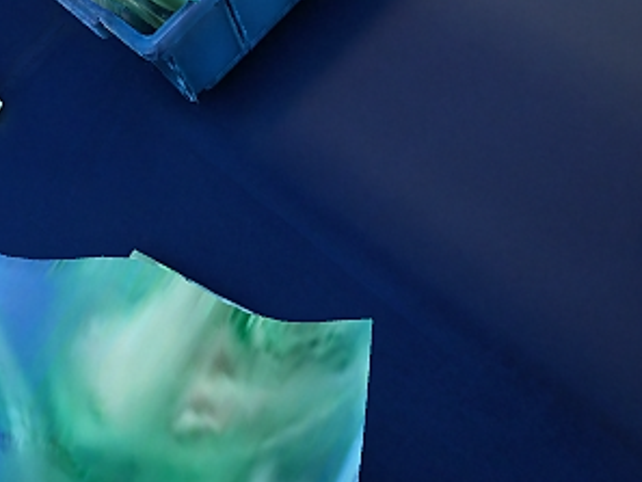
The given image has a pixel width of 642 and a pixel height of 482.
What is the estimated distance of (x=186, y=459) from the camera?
0.095 metres

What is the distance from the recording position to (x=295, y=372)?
0.101 meters

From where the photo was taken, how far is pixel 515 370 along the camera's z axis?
0.183 meters

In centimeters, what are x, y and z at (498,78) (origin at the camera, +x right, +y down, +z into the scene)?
(5.6, -5.4, 21.0)

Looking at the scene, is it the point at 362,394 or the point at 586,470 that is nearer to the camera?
the point at 362,394

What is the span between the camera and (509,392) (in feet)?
0.597

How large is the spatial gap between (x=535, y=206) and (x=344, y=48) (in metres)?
0.083

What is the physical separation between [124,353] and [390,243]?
116mm

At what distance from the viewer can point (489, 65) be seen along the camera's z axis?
0.694 feet

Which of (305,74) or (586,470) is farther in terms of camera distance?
(305,74)

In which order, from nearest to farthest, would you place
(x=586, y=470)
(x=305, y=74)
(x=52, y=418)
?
(x=52, y=418), (x=586, y=470), (x=305, y=74)

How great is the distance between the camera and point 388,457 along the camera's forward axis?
0.178 meters

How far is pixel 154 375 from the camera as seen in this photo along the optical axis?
0.095m

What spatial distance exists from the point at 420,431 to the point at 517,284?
5.1 cm

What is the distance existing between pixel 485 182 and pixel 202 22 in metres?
0.102

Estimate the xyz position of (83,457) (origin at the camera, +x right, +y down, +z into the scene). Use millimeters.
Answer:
(-38, 35, 92)

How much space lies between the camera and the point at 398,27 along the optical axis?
219mm

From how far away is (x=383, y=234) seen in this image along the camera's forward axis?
19.7 cm

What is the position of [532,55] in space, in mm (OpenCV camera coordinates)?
(67, -62, 211)

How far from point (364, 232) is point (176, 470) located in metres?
0.116

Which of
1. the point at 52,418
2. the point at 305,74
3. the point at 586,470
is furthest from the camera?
the point at 305,74

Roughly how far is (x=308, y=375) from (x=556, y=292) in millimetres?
110
